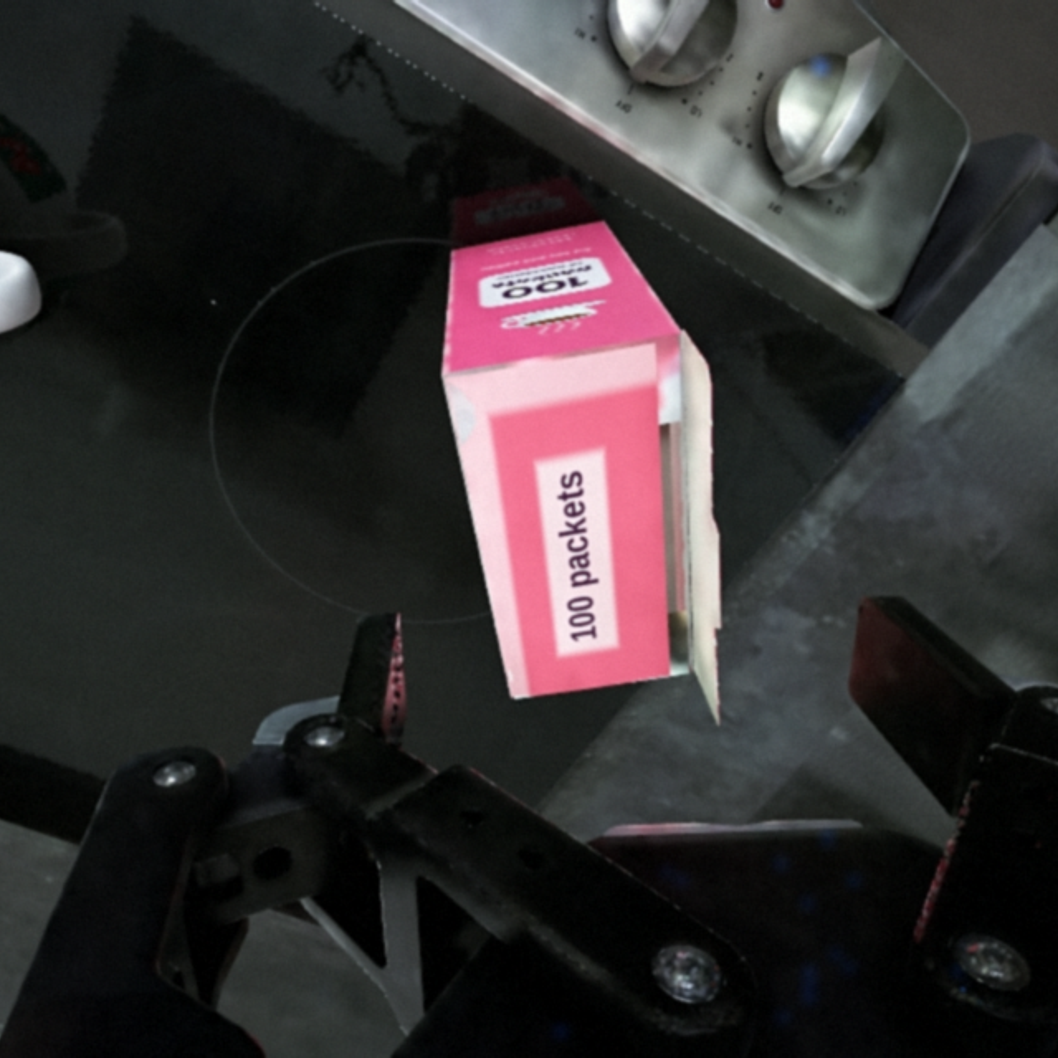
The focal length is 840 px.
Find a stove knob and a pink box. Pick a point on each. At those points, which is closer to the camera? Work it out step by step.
Stove knob: pixel (830, 96), depth ≈ 33.9 cm
Pink box: pixel (579, 410), depth ≈ 24.3 cm
Depths: 24.3 < 33.9
Closer: pink box
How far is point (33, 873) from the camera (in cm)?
57.5
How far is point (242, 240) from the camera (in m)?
0.364
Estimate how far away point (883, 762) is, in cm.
53.3
